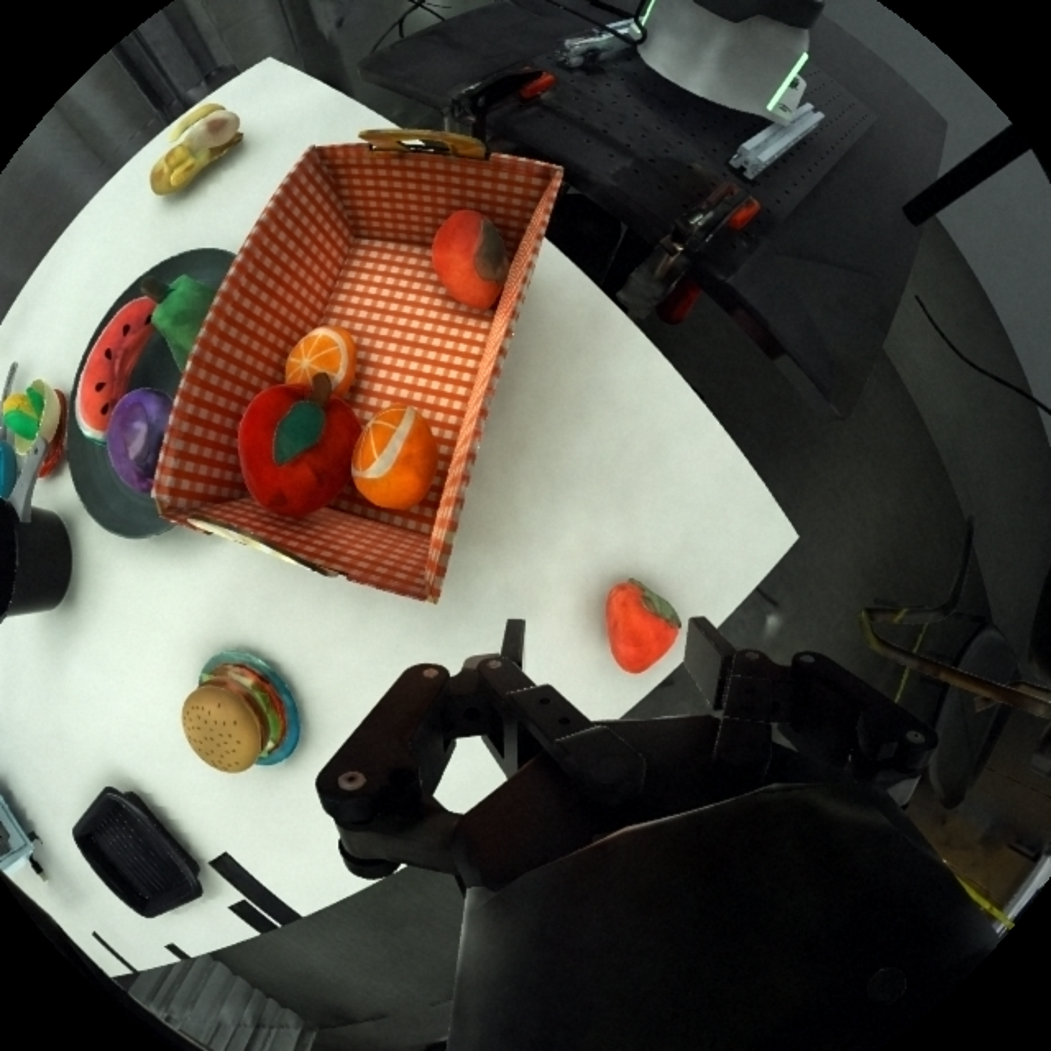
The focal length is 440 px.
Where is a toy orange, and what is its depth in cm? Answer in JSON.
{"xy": [385, 444], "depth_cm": 23.1}
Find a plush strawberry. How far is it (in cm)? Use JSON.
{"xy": [646, 621], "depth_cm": 24.7}
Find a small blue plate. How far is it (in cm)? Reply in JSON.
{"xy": [291, 715], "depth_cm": 27.4}
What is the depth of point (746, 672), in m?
0.108
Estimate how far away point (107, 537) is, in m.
0.272
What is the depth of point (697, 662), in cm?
14.8
